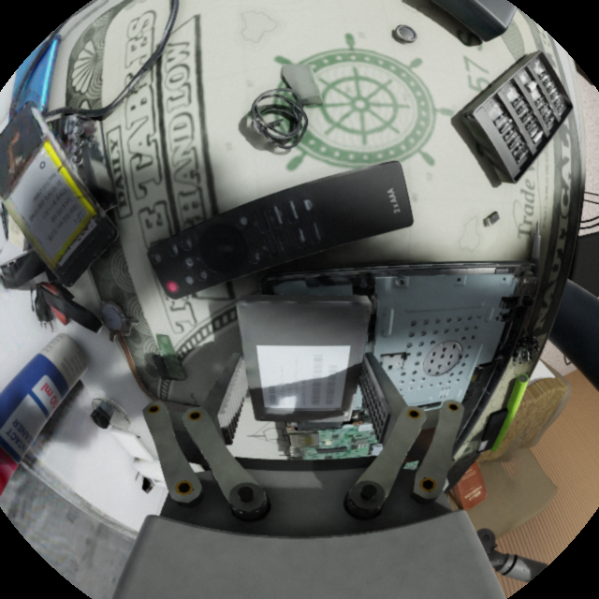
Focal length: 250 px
The straight-line distance between the hard drive near (314, 342) and the black remote control near (361, 193) is 3.5 inches.
The camera sees the screwdriver bit case near (496, 109) at a depth of 4.2 inches.
From the lens, the spray can near (34, 400) is about 5.1 inches away.
The segment joining the screwdriver bit case near (496, 109) and the spray can near (34, 400) has a length of 18.3 inches.
